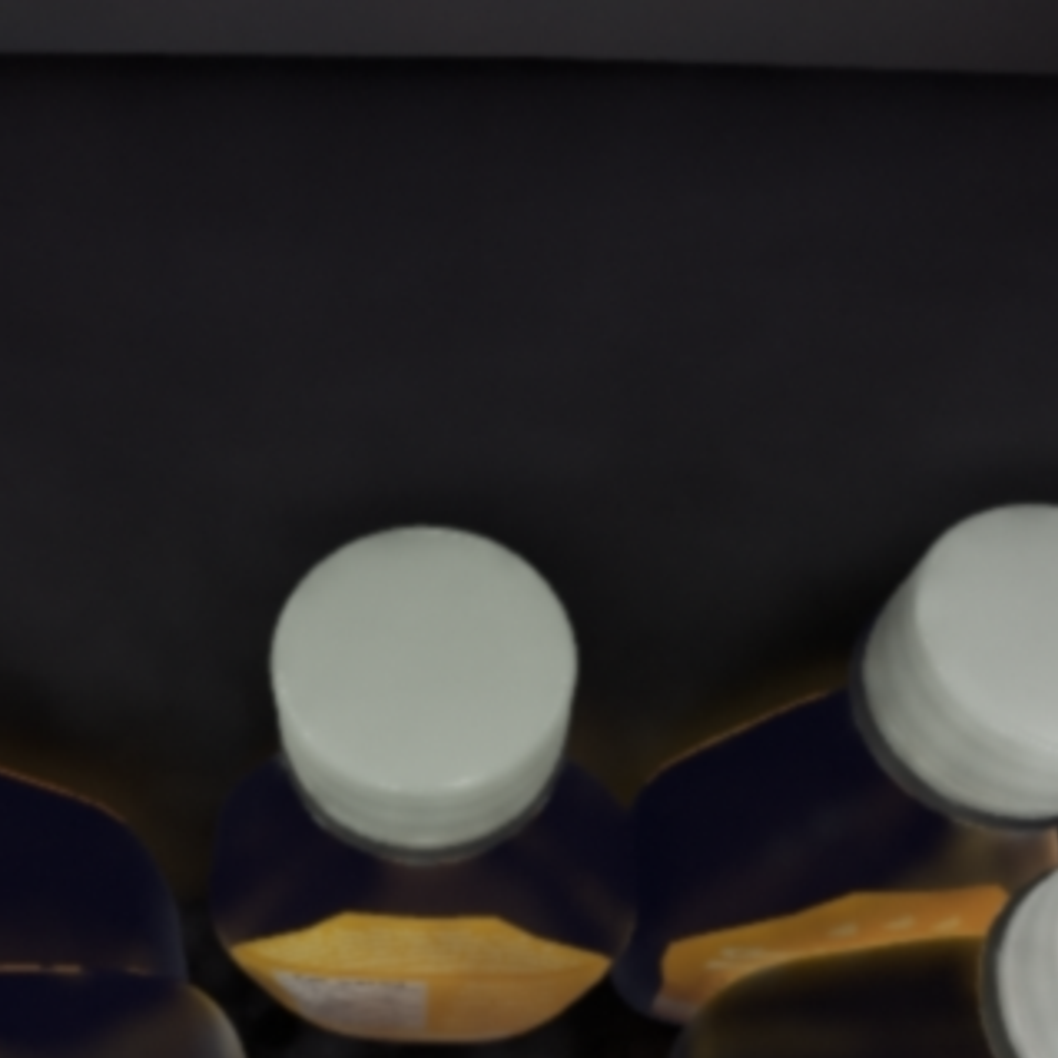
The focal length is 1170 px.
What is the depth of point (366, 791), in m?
0.132
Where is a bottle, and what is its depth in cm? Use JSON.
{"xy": [452, 698], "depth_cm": 13.6}
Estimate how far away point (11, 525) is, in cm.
14.6
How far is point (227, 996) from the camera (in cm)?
28.6
